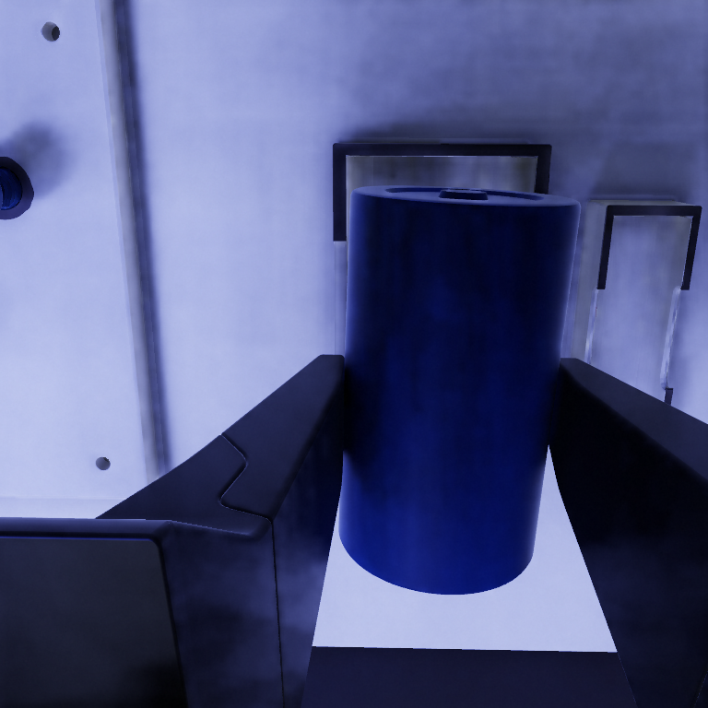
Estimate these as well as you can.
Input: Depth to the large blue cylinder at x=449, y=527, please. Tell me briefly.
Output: 95 mm or so.
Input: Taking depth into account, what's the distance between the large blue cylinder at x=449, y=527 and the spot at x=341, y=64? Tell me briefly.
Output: Approximately 93 mm.
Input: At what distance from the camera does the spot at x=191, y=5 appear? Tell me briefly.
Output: Around 131 mm.
